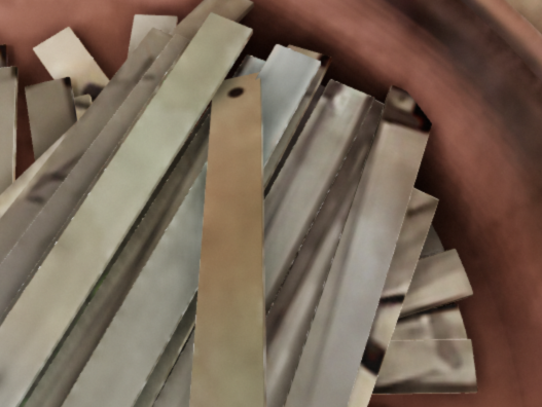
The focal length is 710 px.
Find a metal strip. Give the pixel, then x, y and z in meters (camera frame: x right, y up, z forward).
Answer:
[236,218], at (-0.011, -0.005, 0.228)

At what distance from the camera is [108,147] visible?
0.271 m

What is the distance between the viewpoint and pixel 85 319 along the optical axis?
0.802 feet

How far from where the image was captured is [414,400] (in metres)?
0.294

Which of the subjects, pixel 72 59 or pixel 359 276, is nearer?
pixel 359 276

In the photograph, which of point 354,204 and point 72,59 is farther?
point 72,59

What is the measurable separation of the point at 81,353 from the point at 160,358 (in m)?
0.027

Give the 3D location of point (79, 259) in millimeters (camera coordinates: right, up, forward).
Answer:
(-67, -20, 247)

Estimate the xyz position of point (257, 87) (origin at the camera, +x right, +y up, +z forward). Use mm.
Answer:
(-5, 45, 276)

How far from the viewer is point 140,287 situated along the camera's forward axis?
242mm

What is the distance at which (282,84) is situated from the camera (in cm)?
28.0

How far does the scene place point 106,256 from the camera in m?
0.247

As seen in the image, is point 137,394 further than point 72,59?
No

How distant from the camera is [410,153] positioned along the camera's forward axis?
0.914 ft

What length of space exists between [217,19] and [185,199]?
0.270 feet

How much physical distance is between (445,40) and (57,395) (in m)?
0.185

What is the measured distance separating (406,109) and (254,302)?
12.1 centimetres

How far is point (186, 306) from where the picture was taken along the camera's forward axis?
0.788ft
